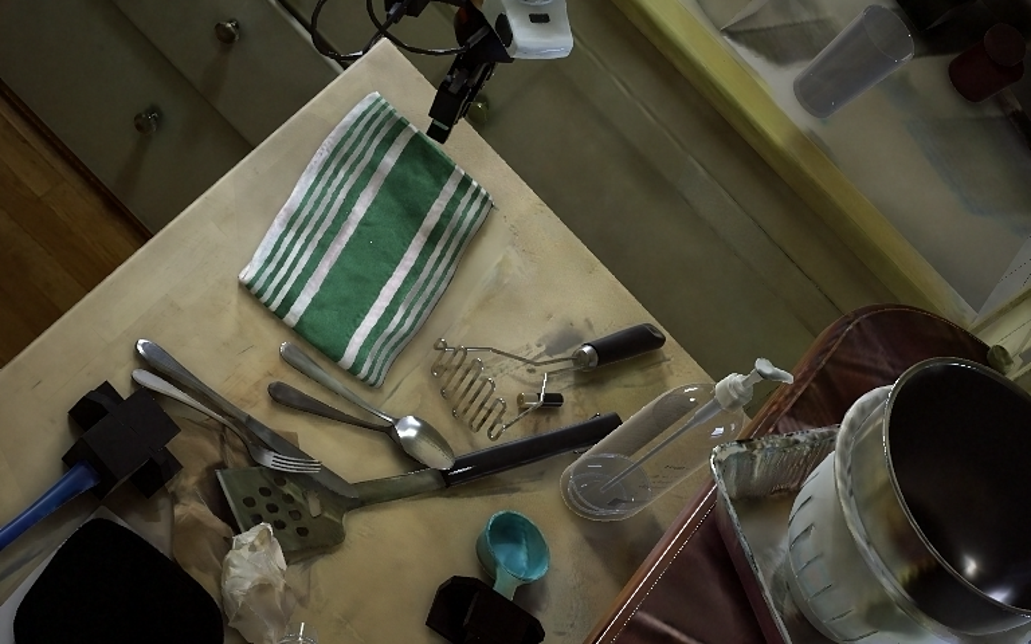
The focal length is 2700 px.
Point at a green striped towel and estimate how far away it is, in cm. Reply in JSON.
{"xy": [376, 285], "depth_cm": 261.2}
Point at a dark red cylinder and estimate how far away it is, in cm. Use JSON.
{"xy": [965, 70], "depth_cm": 335.6}
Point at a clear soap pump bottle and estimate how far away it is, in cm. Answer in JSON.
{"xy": [611, 494], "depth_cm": 258.1}
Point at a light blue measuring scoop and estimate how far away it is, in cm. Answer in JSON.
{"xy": [512, 566], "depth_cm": 253.7}
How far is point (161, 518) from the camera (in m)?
2.33
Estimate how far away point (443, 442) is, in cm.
253.5
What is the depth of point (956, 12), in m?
3.41
